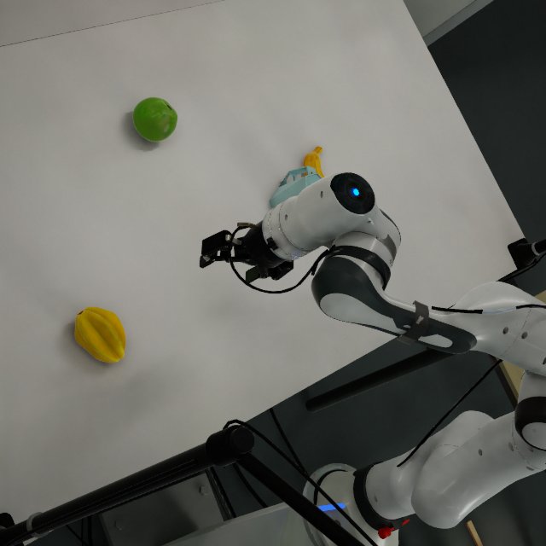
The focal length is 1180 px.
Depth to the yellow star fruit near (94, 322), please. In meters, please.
about 1.96 m

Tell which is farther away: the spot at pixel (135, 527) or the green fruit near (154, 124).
the spot at pixel (135, 527)

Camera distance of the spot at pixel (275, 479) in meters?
about 1.25 m

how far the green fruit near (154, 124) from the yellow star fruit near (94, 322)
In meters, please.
about 0.43 m

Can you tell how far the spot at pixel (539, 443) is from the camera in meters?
about 1.83 m

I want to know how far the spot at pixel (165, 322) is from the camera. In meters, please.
about 2.13 m

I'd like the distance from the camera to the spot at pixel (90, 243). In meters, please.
about 2.09 m

